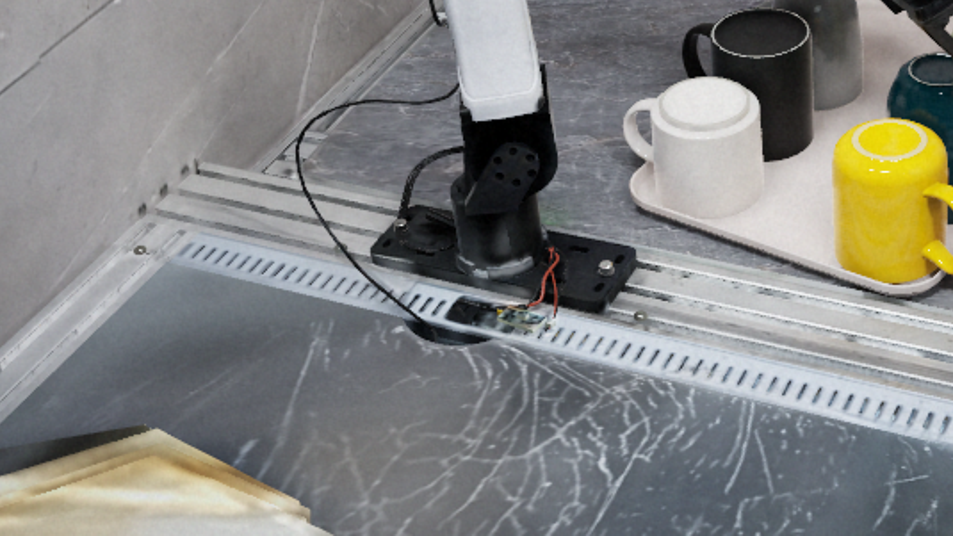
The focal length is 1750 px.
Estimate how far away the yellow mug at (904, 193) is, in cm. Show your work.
True size ≈ 11.7 cm
Edges: (904, 119), (904, 281)
Apparent size = 281 - 119 = 162 px
Depth = focal length · true size / apparent size = 1750 · 11.7 / 162 = 126.4 cm
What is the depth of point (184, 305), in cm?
132.1
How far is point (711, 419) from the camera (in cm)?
116.7
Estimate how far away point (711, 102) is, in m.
1.35
